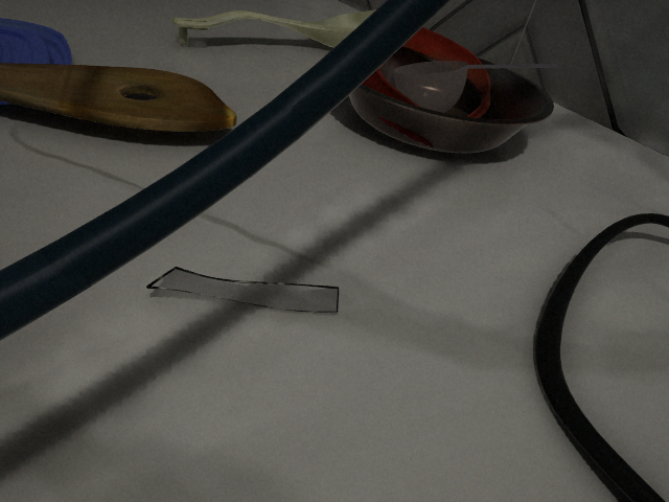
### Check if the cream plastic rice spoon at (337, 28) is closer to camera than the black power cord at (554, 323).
no

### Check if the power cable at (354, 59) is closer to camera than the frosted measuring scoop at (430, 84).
yes

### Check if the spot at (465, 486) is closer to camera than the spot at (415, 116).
yes

